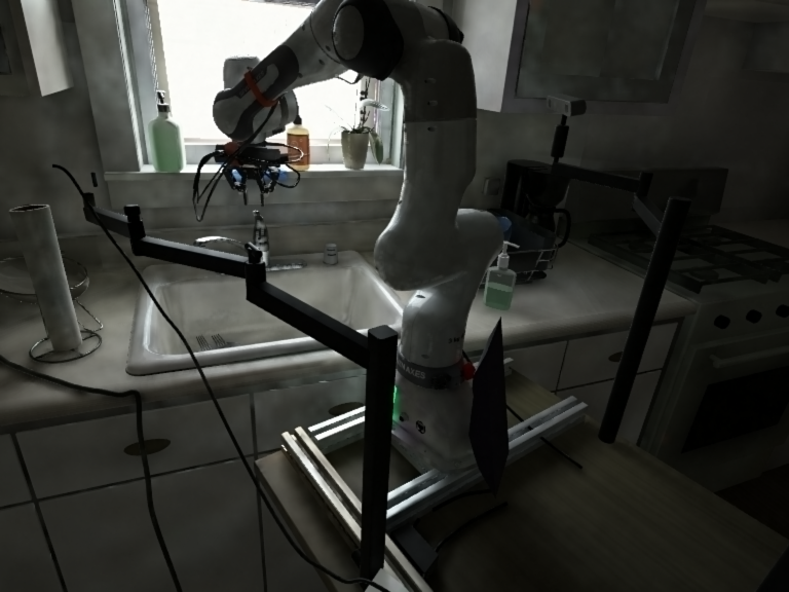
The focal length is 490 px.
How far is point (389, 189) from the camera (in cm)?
158.6
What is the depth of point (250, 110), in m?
0.92
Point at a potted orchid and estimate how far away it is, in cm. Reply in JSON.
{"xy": [351, 160], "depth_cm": 148.9}
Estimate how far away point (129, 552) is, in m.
1.04
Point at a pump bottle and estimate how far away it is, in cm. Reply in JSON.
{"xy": [495, 290], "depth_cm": 126.1}
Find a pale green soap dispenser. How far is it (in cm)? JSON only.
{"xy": [166, 153], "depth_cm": 128.2}
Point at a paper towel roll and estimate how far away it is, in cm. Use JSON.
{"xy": [40, 238], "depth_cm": 88.6}
